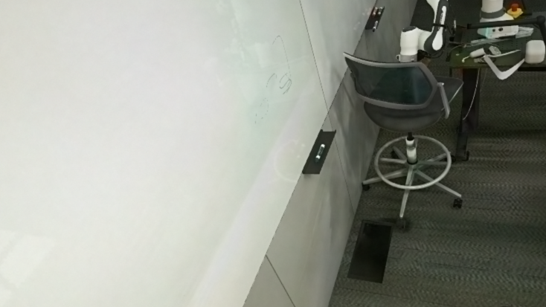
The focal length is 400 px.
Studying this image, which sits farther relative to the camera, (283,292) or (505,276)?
(505,276)

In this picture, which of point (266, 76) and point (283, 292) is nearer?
point (266, 76)

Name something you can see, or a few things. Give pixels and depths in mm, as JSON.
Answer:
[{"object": "office chair", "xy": [388, 94], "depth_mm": 2041}, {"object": "marker tray", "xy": [308, 166], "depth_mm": 1901}]

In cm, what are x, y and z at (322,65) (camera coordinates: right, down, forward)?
(26.0, -44.6, 204.5)

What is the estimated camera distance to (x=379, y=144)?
3.167m

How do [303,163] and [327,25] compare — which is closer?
[303,163]

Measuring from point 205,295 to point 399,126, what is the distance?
140.1cm

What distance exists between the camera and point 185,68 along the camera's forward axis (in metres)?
1.135

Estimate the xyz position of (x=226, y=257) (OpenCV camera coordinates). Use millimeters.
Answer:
(-148, 346, 1341)

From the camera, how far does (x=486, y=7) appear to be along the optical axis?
7.244 feet

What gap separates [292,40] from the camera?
1.724m

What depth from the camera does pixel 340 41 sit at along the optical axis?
2.265 m

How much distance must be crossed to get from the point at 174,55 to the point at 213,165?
34.4 centimetres

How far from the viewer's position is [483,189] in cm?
254.3

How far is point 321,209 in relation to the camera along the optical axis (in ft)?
6.983

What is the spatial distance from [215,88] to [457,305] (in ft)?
5.747

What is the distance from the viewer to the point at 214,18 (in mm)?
1241

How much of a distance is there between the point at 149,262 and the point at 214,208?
0.287 metres
